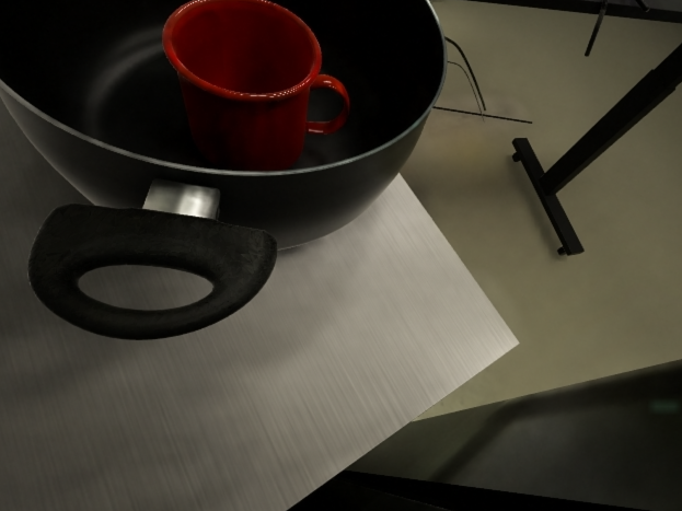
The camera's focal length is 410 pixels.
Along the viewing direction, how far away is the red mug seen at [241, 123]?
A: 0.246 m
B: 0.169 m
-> A
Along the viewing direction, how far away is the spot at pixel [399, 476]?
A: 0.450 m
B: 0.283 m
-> B
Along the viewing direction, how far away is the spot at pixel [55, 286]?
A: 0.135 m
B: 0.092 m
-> A
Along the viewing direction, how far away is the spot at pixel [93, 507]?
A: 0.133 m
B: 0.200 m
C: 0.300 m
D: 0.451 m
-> B
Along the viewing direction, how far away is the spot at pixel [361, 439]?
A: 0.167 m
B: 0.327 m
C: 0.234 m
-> C
